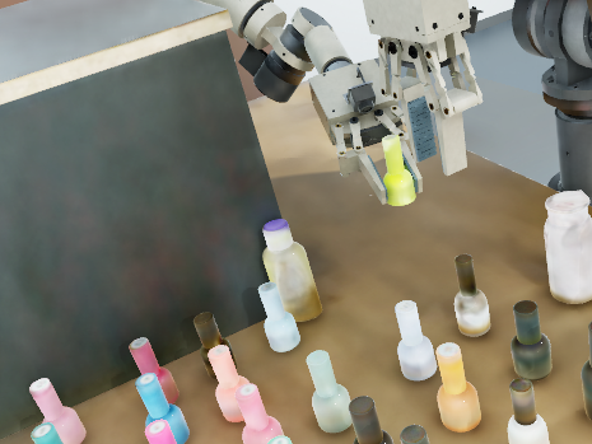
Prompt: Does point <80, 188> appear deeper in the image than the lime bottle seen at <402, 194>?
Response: No.

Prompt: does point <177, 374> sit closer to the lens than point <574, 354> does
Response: No.

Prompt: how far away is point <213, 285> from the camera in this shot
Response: Point <213, 285> has a depth from the camera of 0.682 m.

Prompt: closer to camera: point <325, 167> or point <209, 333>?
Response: Checking point <325, 167> against point <209, 333>, the one with less depth is point <209, 333>.

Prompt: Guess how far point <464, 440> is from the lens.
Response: From the lens, point <464, 440> is about 0.510 m away.

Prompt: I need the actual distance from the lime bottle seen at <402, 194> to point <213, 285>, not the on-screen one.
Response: The distance from the lime bottle seen at <402, 194> to point <213, 285> is 0.208 m.

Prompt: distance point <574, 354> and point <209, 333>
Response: The direct distance between point <574, 354> and point <209, 333> works out to 0.313 m.

